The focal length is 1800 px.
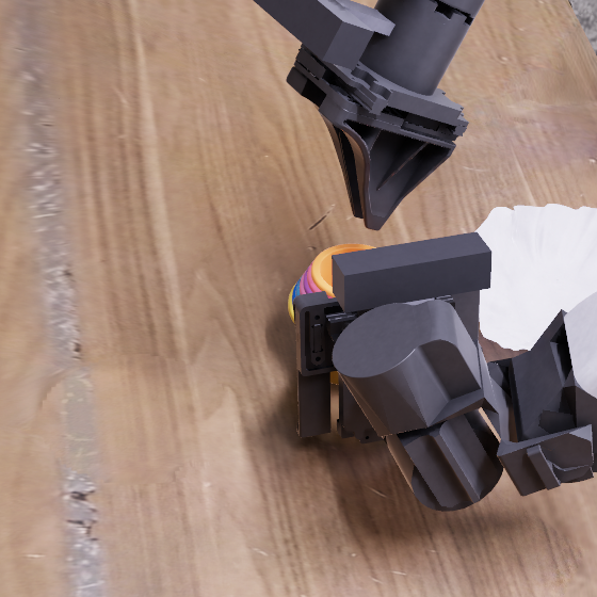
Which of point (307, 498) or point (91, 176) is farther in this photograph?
point (91, 176)

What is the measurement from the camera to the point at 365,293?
3.397ft

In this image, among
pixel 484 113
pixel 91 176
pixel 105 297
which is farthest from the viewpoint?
pixel 484 113

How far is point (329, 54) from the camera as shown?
1006 millimetres

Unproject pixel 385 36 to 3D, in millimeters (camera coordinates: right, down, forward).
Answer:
(52, -156, 1072)

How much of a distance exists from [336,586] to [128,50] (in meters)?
0.62

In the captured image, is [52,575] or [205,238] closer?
[52,575]

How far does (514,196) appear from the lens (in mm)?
1389

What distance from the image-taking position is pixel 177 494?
3.673 ft

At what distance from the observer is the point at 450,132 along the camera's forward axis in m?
1.12

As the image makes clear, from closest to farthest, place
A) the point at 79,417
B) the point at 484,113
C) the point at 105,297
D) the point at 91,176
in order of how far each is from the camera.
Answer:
the point at 79,417, the point at 105,297, the point at 91,176, the point at 484,113

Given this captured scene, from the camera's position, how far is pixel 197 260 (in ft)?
4.29

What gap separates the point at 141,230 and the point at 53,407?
0.20 metres

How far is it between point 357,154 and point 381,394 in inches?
7.37

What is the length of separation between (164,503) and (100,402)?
4.03 inches

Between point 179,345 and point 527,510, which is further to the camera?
point 179,345

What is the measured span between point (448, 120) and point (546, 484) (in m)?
0.24

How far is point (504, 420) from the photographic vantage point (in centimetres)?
101.8

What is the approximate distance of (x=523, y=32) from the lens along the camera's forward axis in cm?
158.8

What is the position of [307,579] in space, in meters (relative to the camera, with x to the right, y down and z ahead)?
(0.005, 0.167, 1.069)

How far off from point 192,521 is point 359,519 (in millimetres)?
103

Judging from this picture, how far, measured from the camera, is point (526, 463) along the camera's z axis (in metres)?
1.00

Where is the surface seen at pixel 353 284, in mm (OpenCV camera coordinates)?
(31, -8, 1030)
